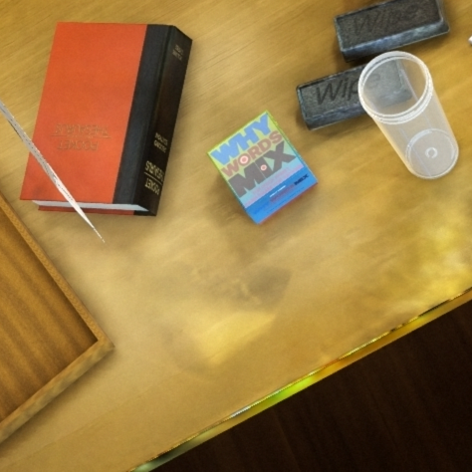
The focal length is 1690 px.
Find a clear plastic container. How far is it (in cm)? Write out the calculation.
Position in the image: (386, 99)
Endpoints: (379, 128), (440, 103)
Size in pixels = √((440 − 379)² + (128 − 103)²) = 66 px
Physical size ≈ 7.1 cm
Depth = focal length × physical size / size in pixels = 1690 × 7.1 / 66 = 181.8 cm
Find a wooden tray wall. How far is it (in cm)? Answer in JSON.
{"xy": [56, 382], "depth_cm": 195.7}
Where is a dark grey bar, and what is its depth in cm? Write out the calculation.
Position in the image: (391, 20)
Endpoints: (337, 40), (445, 7)
Size in pixels = √((445 − 337)² + (40 − 7)²) = 113 px
Physical size ≈ 13.1 cm
Depth = focal length × physical size / size in pixels = 1690 × 13.1 / 113 = 195.9 cm
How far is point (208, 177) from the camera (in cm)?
201.4
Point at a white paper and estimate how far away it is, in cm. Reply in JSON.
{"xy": [45, 165], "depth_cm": 178.4}
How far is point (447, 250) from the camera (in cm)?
189.0
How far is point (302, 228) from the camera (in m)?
1.954
